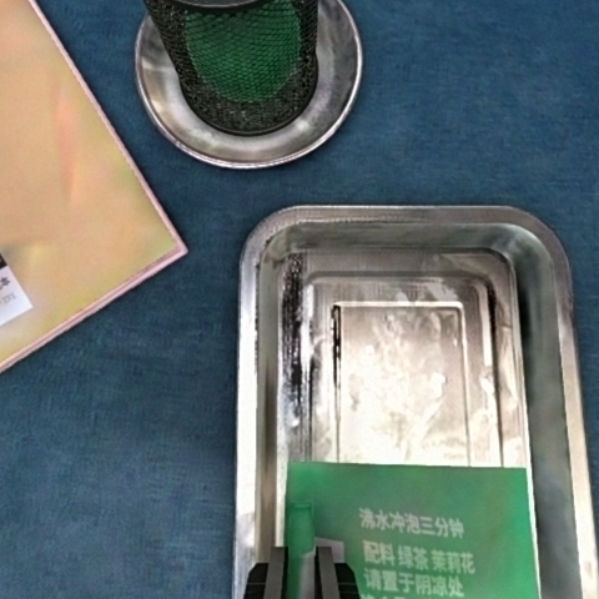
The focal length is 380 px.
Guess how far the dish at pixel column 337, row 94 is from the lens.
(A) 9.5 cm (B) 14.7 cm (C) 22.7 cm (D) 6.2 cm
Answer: (C) 22.7 cm
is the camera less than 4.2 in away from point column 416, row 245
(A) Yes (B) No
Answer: (B) No
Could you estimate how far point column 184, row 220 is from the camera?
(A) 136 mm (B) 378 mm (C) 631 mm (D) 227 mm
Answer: (D) 227 mm
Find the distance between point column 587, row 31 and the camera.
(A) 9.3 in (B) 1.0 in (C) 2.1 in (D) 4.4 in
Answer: (A) 9.3 in
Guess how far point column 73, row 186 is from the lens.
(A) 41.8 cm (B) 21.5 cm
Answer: (B) 21.5 cm
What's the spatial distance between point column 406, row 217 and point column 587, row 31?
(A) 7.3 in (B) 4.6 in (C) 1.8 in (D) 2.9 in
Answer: (A) 7.3 in
